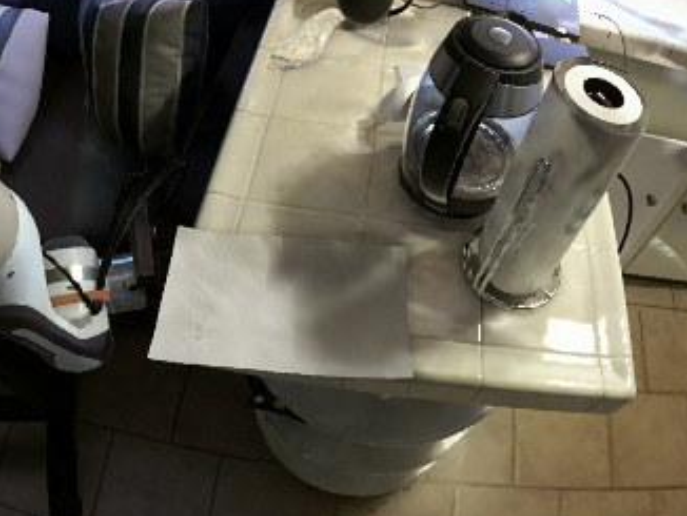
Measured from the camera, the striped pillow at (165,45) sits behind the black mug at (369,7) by 0.3 metres.
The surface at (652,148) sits 1.3 metres from the camera.
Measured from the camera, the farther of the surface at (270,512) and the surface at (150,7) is the surface at (270,512).
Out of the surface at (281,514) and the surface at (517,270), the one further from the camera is the surface at (281,514).
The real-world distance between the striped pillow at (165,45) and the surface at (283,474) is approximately 1.1 metres.
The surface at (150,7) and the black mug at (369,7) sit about 0.5 metres from each other.
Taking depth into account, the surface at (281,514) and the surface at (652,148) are 1.3 metres apart.
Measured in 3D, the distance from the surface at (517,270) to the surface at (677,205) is 1.1 metres.
